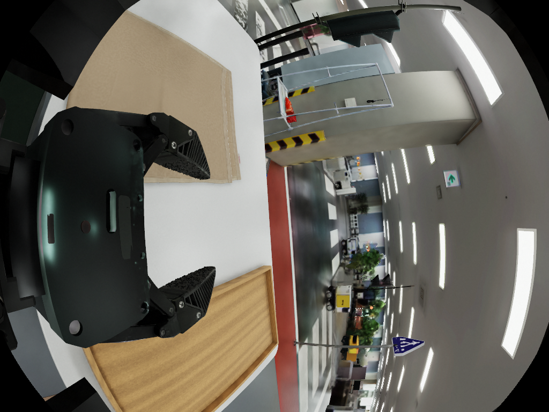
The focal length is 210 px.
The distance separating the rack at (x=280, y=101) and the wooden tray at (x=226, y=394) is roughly 215.5 cm.
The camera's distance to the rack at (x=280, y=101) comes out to 189.3 cm.
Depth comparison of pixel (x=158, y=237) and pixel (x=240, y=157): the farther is pixel (x=240, y=157).
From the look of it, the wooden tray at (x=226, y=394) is 31.3 cm from the camera.
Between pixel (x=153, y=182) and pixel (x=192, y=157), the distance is 18.6 cm.
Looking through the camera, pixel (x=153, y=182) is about 28.1 cm away.
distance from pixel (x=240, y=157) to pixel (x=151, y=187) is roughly 28.1 cm
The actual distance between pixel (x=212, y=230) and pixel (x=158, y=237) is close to 12.9 cm.
